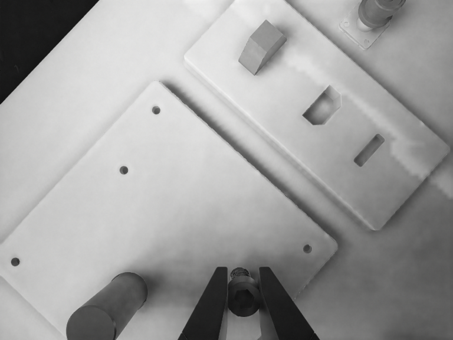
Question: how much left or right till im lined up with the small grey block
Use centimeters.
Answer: Right by 1 centimetre.

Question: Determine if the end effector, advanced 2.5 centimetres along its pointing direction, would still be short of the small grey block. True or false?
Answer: True.

